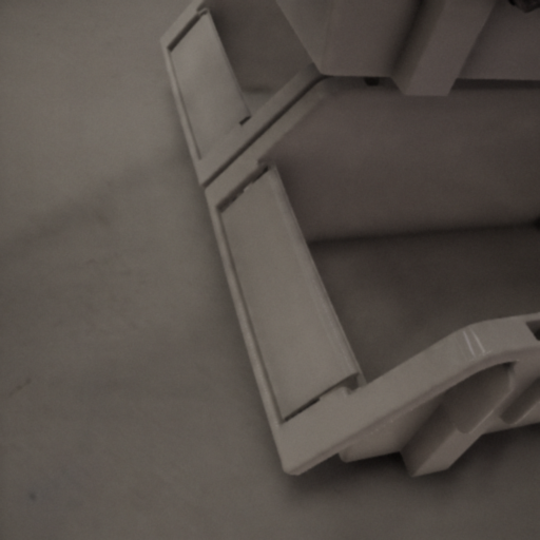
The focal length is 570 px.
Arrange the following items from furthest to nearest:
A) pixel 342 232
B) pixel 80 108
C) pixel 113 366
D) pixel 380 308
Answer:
pixel 80 108 > pixel 342 232 > pixel 380 308 > pixel 113 366

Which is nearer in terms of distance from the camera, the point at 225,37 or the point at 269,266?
the point at 269,266

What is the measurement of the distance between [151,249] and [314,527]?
12.8 centimetres

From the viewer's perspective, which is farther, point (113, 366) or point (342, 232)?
point (342, 232)

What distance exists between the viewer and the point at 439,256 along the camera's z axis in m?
0.264

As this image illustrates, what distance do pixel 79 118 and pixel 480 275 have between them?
0.213 m

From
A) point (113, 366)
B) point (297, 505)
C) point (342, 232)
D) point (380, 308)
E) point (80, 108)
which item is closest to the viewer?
point (297, 505)

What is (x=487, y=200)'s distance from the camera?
0.269 metres

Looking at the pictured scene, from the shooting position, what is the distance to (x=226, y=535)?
0.172 metres

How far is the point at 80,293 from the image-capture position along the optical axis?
222 mm

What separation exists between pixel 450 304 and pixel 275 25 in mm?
174

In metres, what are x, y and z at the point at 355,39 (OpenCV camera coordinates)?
(0.023, -0.061, 0.151)

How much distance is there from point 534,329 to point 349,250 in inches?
4.71

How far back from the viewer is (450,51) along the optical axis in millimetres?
151

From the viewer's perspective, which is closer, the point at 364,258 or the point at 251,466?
the point at 251,466

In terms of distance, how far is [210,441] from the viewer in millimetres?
191

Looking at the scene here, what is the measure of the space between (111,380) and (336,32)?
0.134 m

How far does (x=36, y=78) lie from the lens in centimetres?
31.3

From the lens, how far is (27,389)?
0.193 m

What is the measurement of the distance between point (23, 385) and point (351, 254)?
0.143 m

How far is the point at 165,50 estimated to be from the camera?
29.6 cm

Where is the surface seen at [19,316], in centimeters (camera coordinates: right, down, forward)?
(-9.2, 1.7, 21.1)

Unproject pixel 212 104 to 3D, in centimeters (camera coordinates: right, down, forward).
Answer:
(-2.5, -7.2, 25.0)
